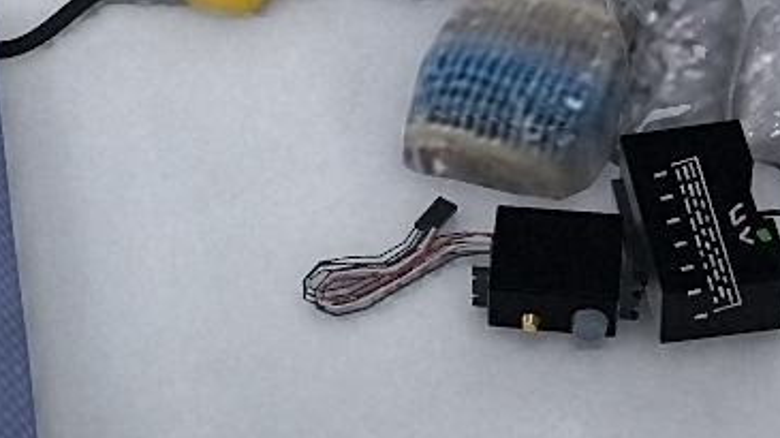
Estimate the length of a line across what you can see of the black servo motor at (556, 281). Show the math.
Real size ≈ 4.1 cm
Endpoints: (553, 330), (562, 209)
Size in pixels = √((562 - 553)² + (330 - 209)²) = 121 px
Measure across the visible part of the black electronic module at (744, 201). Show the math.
Real size ≈ 7.4 cm
Endpoints: (733, 120), (762, 330)
Size in pixels = √((762 - 733)² + (330 - 120)²) = 212 px
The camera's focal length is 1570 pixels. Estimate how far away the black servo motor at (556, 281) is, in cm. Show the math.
Depth = focal length × real size / size in pixels = 1570 × 4.1 / 121 = 53.2 cm
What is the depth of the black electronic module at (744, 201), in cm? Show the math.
Depth = focal length × real size / size in pixels = 1570 × 7.4 / 212 = 54.8 cm
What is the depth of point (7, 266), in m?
0.57
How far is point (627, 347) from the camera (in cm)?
52.6
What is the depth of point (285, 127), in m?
0.62
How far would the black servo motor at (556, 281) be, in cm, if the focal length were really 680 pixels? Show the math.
Depth = focal length × real size / size in pixels = 680 × 4.1 / 121 = 23.0 cm
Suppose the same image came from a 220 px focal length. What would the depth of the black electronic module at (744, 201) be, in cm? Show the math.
Depth = focal length × real size / size in pixels = 220 × 7.4 / 212 = 7.7 cm
